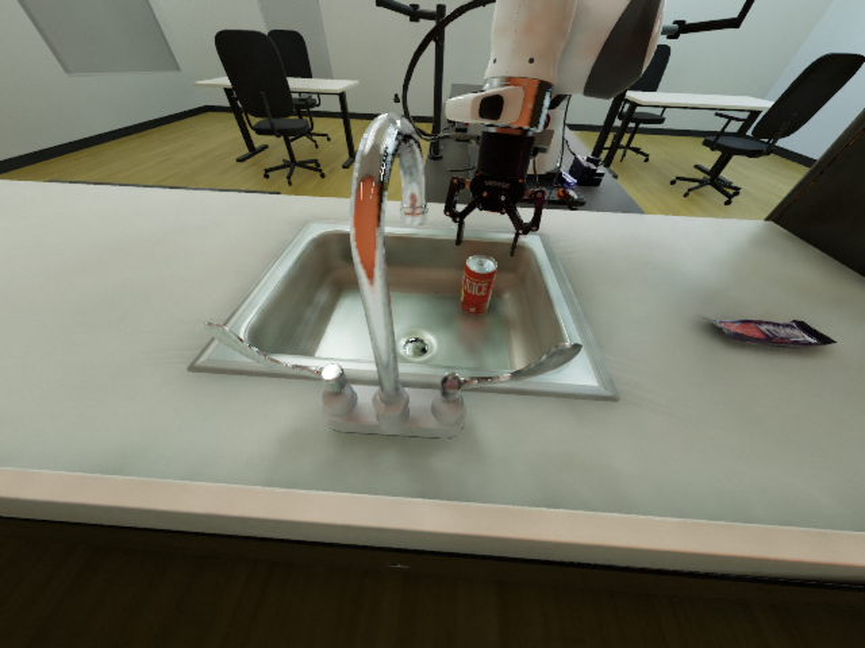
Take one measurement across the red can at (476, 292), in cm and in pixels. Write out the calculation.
Real size ≈ 11.1 cm
Opposite edges: (474, 314), (482, 255)
Size in the image = √((482 − 474)² + (314 − 255)²) = 60 px
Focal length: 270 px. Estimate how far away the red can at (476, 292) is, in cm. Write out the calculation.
Distance from the camera = focal length × real size ÷ size in the image = 270 × 11.1 ÷ 60 = 50.0 cm
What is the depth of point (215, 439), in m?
0.258
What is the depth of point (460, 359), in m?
0.464
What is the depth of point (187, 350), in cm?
32.7
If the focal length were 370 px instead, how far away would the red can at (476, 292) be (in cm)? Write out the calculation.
Distance from the camera = focal length × real size ÷ size in the image = 370 × 11.1 ÷ 60 = 68.5 cm
